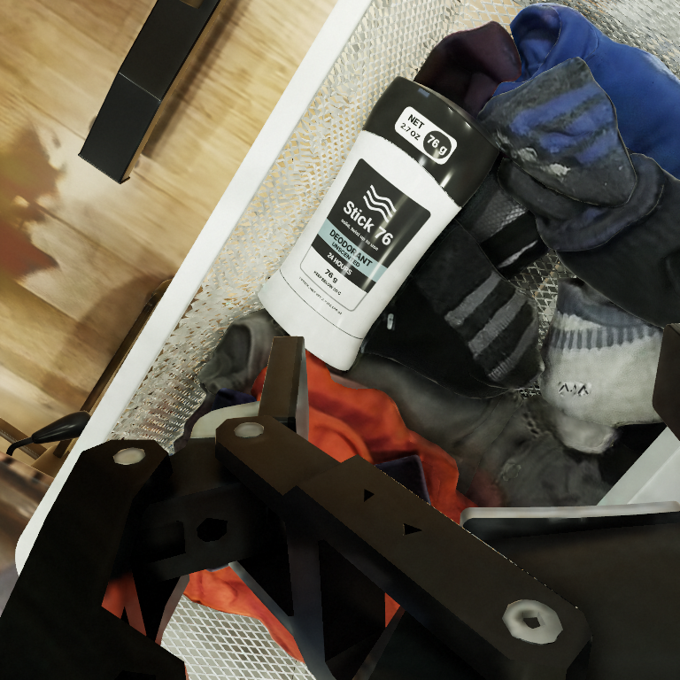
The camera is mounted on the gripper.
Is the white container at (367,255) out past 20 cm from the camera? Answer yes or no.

yes

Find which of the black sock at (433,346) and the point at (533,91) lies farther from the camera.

the black sock at (433,346)

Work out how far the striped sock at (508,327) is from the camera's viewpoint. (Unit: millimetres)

370 mm

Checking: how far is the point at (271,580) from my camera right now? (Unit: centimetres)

11.8 cm

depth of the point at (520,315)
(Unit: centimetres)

37.6 cm

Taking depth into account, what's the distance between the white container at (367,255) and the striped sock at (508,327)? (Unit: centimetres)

8.1 cm

